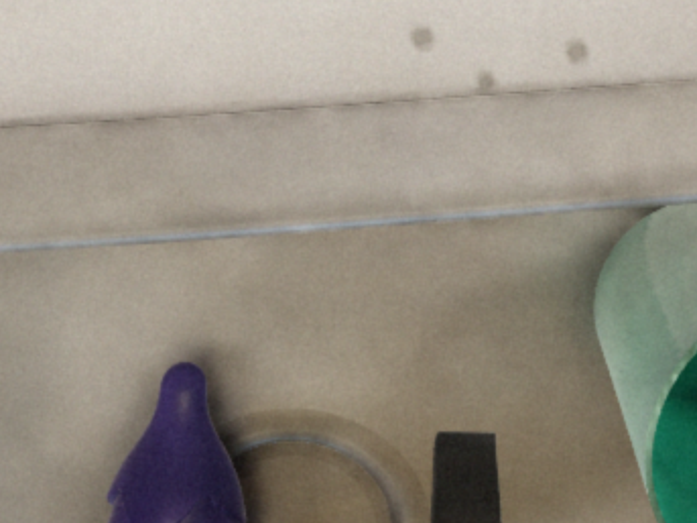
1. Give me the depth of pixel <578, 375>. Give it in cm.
Around 26.3 centimetres.
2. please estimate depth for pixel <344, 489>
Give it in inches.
That's 10.7 inches.
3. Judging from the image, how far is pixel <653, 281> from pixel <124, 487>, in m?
Roughly 0.095 metres in a straight line.
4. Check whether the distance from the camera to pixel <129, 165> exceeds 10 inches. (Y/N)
N.
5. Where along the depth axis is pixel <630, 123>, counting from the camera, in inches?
7.0 inches.
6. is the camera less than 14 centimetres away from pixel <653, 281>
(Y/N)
N.
